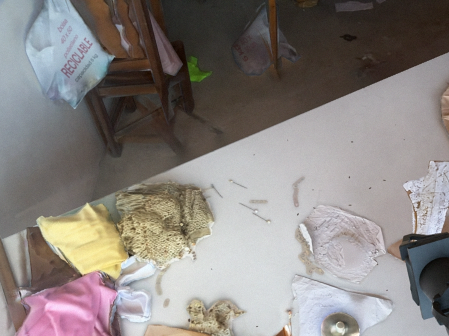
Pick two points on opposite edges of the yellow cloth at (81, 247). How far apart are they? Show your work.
Real size ≈ 13.7 cm
Opposite edges: (60, 258), (117, 230)
Size in pixels = sqrt((117 - 60)^2 + (258 - 230)^2) = 64 px
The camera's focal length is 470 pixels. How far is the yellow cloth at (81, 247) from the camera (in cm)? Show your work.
Distance = focal length * real size / size in pixels = 470 * 13.7 / 64 = 100.6 cm
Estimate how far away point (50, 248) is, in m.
1.064
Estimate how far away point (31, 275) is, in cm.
101.3
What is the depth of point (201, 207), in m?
1.079
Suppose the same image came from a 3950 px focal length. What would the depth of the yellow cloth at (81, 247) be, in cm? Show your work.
Distance = focal length * real size / size in pixels = 3950 * 13.7 / 64 = 845.5 cm
